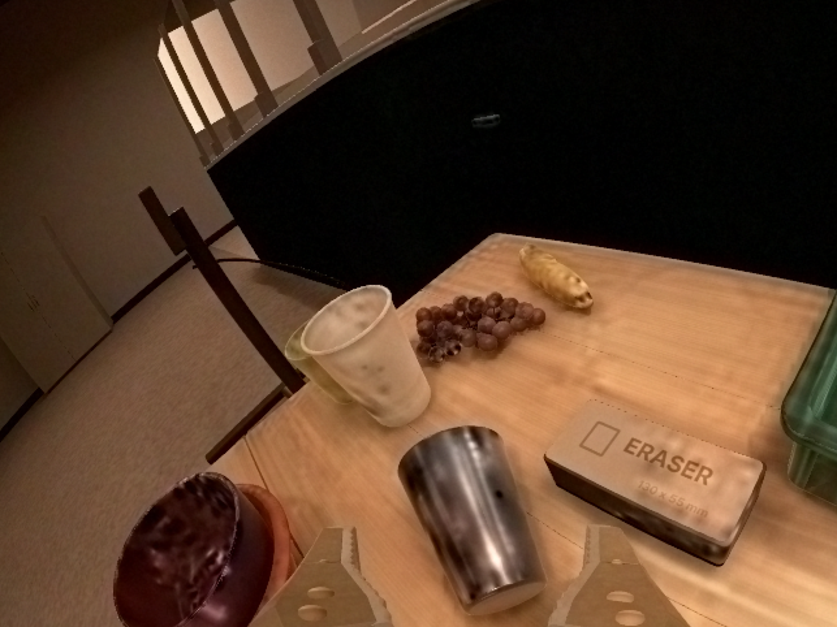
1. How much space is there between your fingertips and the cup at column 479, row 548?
50 millimeters
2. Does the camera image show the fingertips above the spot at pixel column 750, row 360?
no
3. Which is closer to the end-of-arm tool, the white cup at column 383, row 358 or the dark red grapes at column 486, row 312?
the white cup
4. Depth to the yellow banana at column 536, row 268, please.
450 millimeters
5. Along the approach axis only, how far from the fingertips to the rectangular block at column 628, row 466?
66 millimeters
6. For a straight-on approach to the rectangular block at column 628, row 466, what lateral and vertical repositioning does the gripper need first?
right by 89 millimeters, then up by 16 millimeters
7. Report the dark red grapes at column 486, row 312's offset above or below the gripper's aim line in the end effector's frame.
up by 121 millimeters
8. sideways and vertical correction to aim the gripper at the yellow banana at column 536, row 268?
right by 67 millimeters, then up by 167 millimeters
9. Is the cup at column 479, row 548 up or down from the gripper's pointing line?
down
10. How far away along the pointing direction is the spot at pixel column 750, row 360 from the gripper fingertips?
120 millimeters
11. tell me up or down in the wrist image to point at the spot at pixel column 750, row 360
up
